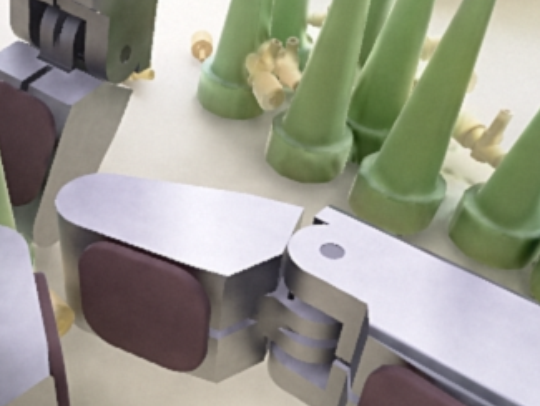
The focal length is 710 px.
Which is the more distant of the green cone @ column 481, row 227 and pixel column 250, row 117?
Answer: Pixel column 250, row 117
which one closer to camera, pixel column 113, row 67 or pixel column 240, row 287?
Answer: Pixel column 240, row 287
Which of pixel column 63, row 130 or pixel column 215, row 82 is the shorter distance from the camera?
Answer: Pixel column 63, row 130
